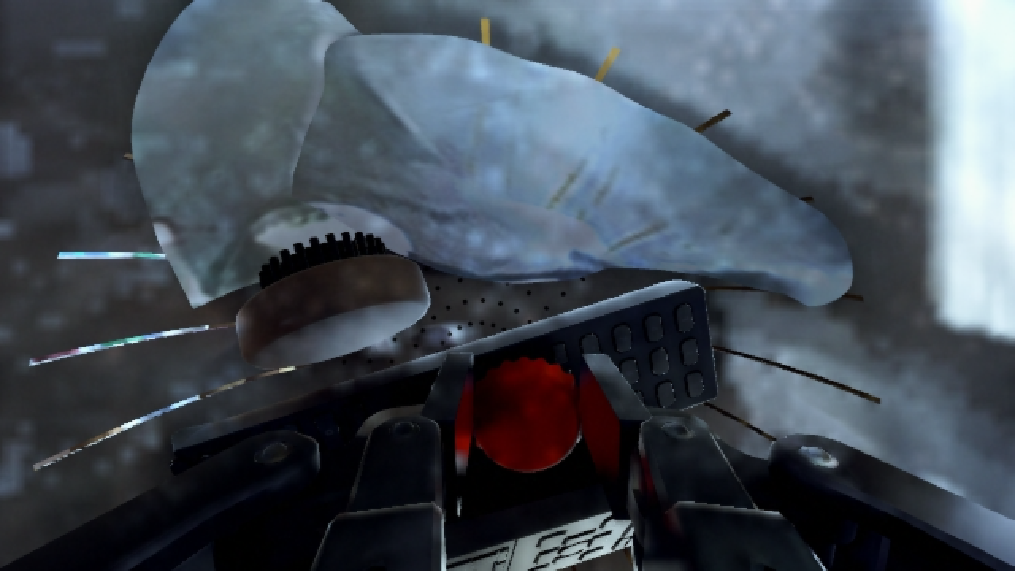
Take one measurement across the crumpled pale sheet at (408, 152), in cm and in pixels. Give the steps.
Physical span ≈ 12.3 cm
Endpoints: (133, 154), (724, 151)
Span in the image = sqrt((724 - 133)^2 + (154 - 151)^2) = 591 px
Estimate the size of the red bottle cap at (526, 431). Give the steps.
Physical span ≈ 3.2 cm
Endpoints: (526, 358), (526, 472)
Span in the image = 472 - 358 = 114 px
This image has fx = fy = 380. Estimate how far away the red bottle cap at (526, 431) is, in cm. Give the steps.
Depth = focal length * physical span / span in the image = 380 * 3.2 / 114 = 10.7 cm
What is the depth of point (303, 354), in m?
0.132
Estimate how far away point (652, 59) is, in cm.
7.8
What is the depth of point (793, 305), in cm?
10.9
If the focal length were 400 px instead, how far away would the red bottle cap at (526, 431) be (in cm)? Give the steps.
Depth = focal length * physical span / span in the image = 400 * 3.2 / 114 = 11.2 cm
